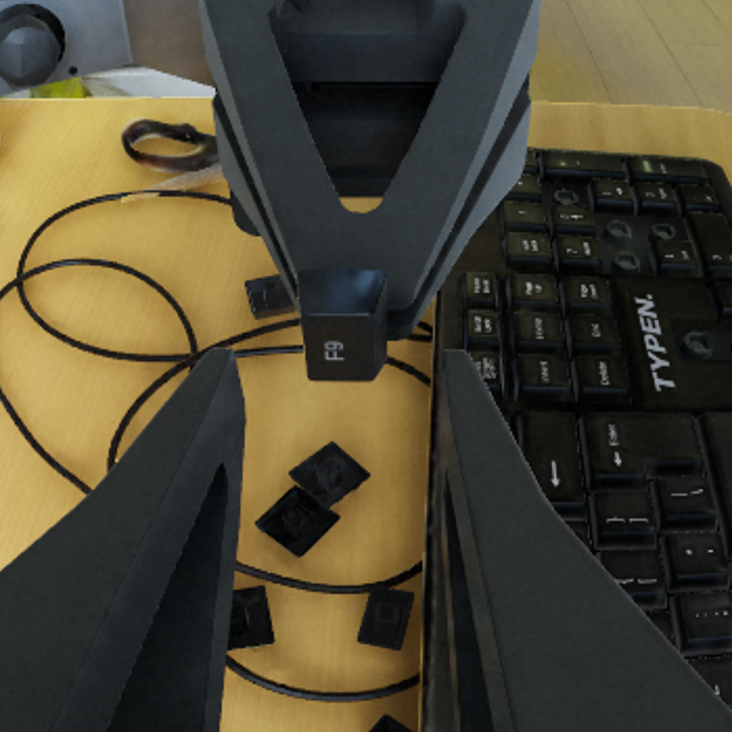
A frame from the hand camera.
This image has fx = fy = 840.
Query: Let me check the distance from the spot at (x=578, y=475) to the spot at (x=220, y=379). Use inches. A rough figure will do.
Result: about 6 inches
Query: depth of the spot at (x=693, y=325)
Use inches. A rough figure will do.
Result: about 11 inches
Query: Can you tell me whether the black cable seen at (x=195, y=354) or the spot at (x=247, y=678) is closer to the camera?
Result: the spot at (x=247, y=678)
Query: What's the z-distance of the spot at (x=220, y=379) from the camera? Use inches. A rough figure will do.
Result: about 4 inches
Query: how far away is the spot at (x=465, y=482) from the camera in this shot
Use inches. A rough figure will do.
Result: about 3 inches
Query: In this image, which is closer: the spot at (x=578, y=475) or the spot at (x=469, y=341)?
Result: the spot at (x=578, y=475)
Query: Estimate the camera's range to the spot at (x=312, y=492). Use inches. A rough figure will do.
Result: about 10 inches
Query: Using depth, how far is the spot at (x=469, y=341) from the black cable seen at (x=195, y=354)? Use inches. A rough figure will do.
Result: about 4 inches
